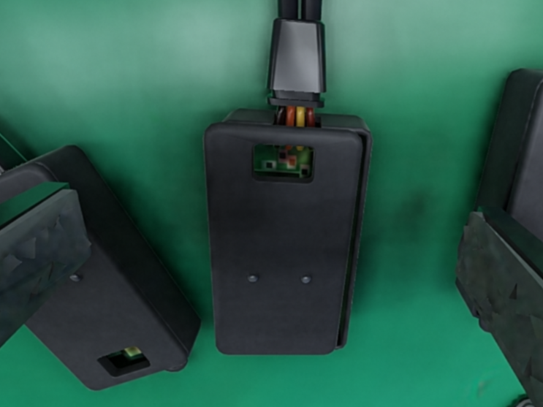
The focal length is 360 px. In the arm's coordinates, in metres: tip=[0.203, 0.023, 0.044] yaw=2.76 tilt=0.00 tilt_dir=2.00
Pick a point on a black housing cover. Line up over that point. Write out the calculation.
Black housing cover: pixel (308, 221)
Going straight down, the gripper lands at: (282, 205)
Error right in the image ≈ 0.006 m
Error up in the image ≈ -0.004 m
Image right, in the arm's axes = (cos(yaw), sin(yaw)) = (cos(2.76), sin(2.76)) = (-0.928, 0.372)
Image up, in the arm's axes = (-sin(yaw), cos(yaw)) = (-0.372, -0.928)
Move = error right × image right + error up × image up = 0.006 × (-0.928, 0.372) + (-0.004) × (-0.372, -0.928) = (-0.004, 0.006) m
New position = tip + move = (0.203, 0.023) + (-0.004, 0.006) = (0.199, 0.029) m
Distance to move = √((-0.004)² + 0.006²) = 0.007 m
Already lined up (within 0.02 m)? 0.007 < 0.02, so yes
